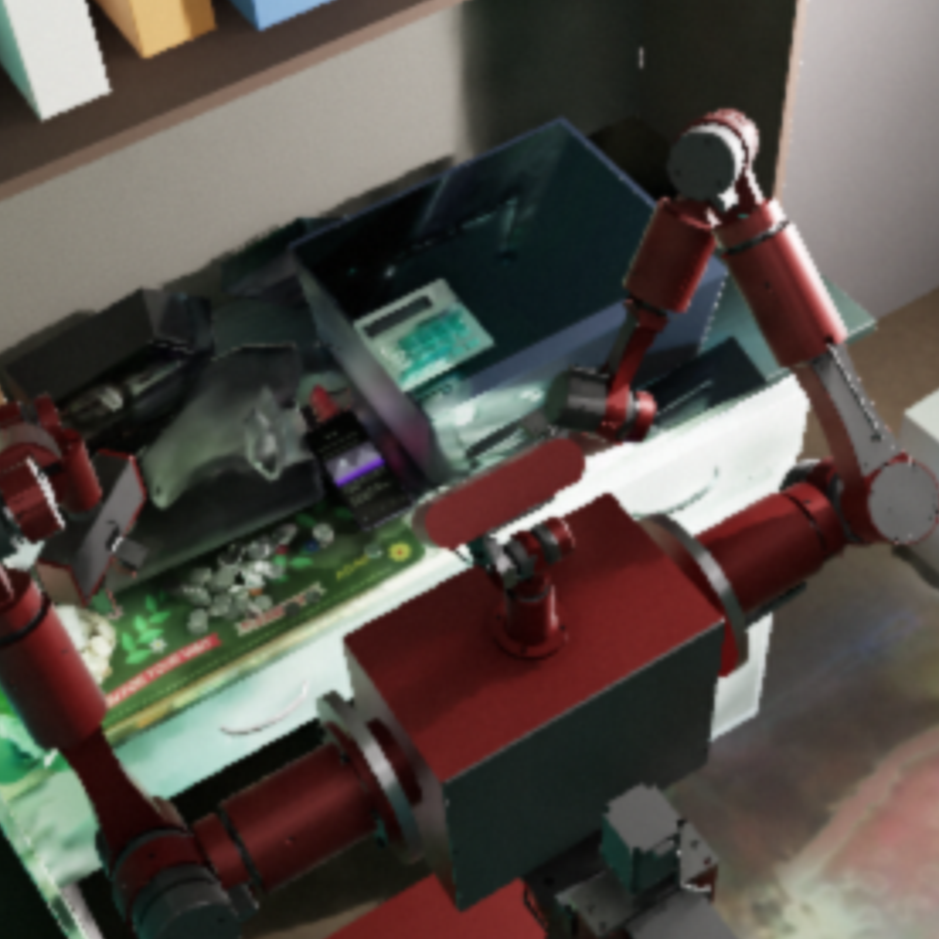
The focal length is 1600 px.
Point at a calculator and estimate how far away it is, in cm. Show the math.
Location: (440, 321)
Edges: (378, 356), (468, 311)
Size in pixels = sqrt((468 - 378)**2 + (356 - 311)**2) = 101 px
True size ~ 13.1 cm
Depth = focal length * true size / size in pixels = 1600 * 13.1 / 101 = 207.5 cm
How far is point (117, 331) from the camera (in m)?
2.129
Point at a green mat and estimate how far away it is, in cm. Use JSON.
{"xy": [154, 620], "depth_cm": 200.0}
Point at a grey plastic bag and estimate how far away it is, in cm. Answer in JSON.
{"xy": [236, 399], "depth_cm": 212.3}
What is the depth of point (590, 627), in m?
1.468
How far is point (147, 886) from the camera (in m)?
1.412
